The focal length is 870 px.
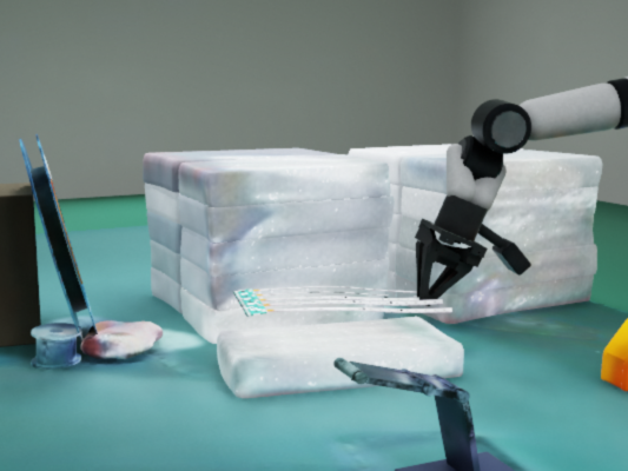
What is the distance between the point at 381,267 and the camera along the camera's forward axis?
4.360 ft

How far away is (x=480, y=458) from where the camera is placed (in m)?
0.85

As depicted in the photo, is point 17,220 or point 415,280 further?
point 415,280

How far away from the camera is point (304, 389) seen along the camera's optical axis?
1.04 metres

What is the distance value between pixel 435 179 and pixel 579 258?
0.29m

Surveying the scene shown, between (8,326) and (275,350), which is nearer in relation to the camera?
(275,350)

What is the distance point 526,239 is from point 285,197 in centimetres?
40.5

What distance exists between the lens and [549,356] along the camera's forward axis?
1.18m

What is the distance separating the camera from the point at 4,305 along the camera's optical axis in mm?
1211

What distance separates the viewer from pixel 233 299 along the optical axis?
1.23 m

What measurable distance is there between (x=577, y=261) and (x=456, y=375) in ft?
1.43

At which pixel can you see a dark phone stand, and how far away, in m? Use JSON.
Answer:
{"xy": [451, 410], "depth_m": 0.795}

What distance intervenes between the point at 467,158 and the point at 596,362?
32.4cm

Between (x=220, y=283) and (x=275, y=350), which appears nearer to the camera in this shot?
(x=275, y=350)

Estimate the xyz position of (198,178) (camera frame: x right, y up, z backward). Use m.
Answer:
(-0.163, 0.081, -1.226)

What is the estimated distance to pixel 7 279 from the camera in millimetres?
1206

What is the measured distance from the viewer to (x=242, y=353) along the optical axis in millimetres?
1042

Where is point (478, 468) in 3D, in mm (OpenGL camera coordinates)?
(151, -213, -792)
